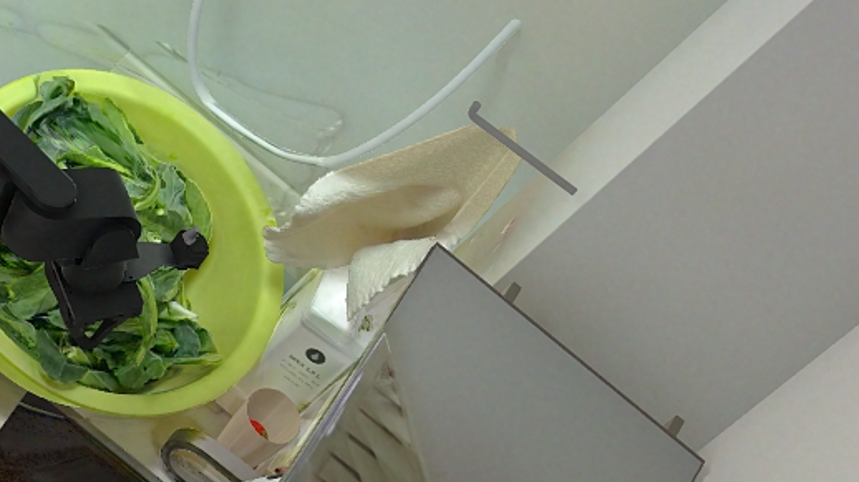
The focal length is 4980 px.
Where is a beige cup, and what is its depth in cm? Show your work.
Position in the image: (284, 414)
Edge pixels: (238, 407), (286, 445)
Apparent span = sqrt((286 - 238)^2 + (445 - 407)^2) = 61 px
Real span ≈ 5.7 cm
Distance from the camera = focal length * real span / apparent span = 4980 * 5.7 / 61 = 465.3 cm
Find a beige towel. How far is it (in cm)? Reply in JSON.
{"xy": [398, 227], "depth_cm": 454.7}
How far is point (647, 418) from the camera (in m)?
4.313
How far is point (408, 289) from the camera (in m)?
4.243
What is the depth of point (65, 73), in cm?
467.8
